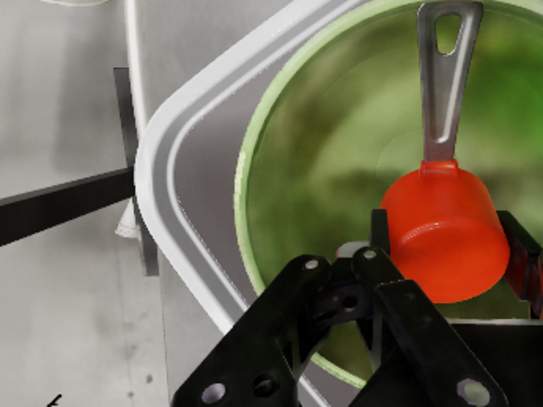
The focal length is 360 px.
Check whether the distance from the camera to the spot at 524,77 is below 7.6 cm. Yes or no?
no
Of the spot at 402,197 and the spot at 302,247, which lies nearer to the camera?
spot at 402,197
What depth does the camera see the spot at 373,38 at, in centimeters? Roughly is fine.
13
